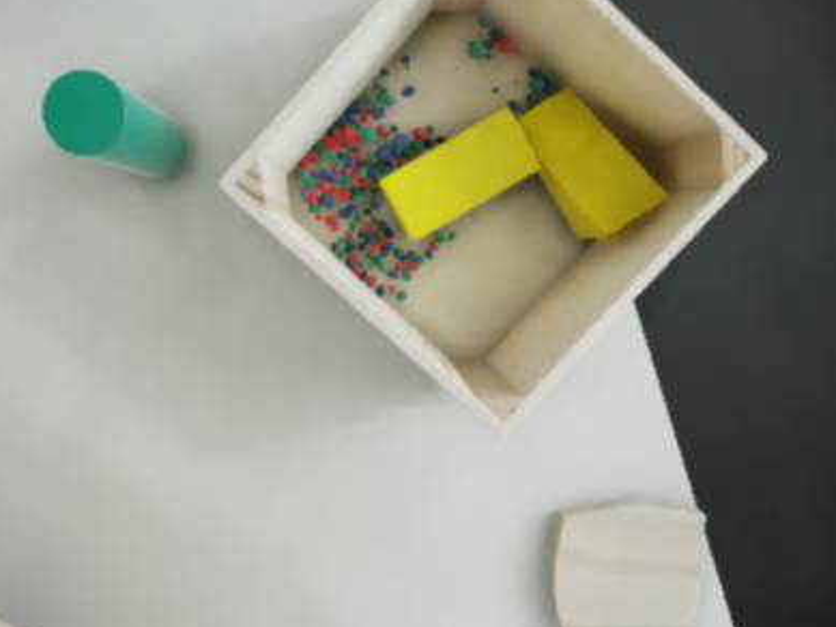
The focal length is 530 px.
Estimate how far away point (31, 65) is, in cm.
23.7
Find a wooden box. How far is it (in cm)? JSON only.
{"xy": [510, 314], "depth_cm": 24.1}
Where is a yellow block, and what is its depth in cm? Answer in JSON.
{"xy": [611, 200], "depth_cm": 20.8}
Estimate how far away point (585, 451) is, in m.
0.25
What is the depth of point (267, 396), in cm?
24.8
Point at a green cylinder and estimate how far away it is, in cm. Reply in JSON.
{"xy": [132, 144], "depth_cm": 18.9}
